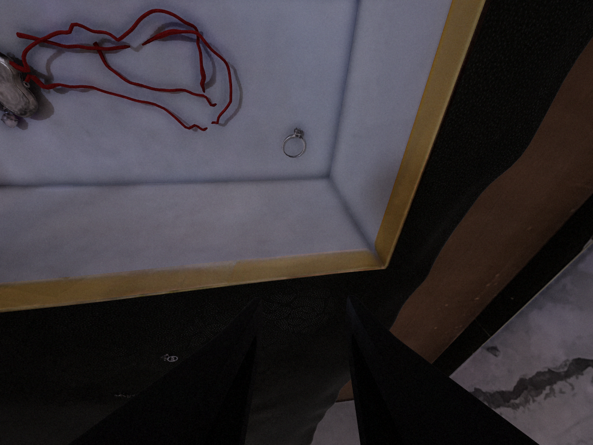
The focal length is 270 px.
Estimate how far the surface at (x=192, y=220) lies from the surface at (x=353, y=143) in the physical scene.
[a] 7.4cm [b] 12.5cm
[b] 12.5cm
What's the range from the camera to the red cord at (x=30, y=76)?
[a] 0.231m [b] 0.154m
[b] 0.154m
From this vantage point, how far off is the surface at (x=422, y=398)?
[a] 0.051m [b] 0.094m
[a] 0.051m
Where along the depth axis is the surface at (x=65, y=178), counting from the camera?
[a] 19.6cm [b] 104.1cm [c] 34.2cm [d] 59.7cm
[a] 19.6cm
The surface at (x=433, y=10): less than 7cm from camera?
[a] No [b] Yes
[a] No
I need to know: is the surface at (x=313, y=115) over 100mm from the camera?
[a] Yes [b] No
[a] Yes
